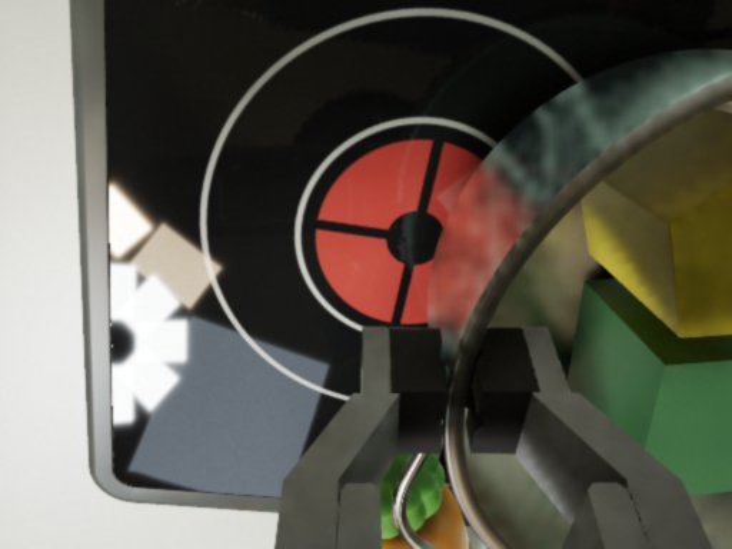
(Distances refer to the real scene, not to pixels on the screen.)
From the spot at (0,381) to the spot at (248,193) it is 9 centimeters.
The spot at (0,381) has a depth from the camera of 17 centimeters.
Comparing how far the spot at (395,77) and the spot at (482,415) are from the camera, the farther is the spot at (395,77).
When the spot at (206,412) and the spot at (248,193) are compared by camera distance, the farther is the spot at (206,412).
The image puts the spot at (564,85) at a depth of 14 centimeters.
